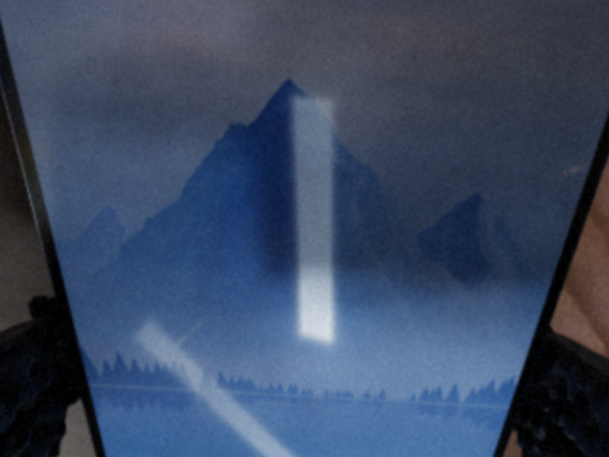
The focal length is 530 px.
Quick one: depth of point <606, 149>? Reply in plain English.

64 millimetres, roughly.

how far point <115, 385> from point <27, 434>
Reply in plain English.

Close to 14 millimetres.

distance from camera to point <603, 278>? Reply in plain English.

I'd estimate 153 millimetres.

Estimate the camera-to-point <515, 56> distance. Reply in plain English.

Estimated at 60 millimetres.

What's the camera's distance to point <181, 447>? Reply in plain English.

I'd estimate 95 millimetres.

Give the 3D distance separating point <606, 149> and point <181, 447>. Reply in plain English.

I get 83 millimetres.

